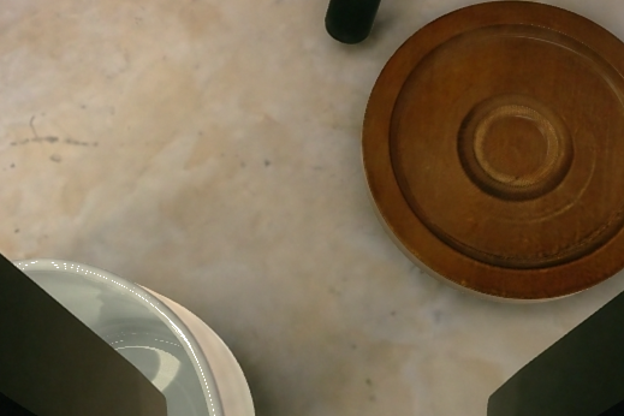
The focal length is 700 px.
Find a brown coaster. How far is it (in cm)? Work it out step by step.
Position in the image: (520, 91)
Edge pixels: (519, 0), (519, 302)
Span in pixels = 302 - 0 = 302 px
Real span ≈ 11.1 cm
Distance = focal length · real span / span in pixels = 700 · 11.1 / 302 = 25.7 cm
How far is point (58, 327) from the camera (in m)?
0.065
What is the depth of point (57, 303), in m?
0.065
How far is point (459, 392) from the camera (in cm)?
23.8
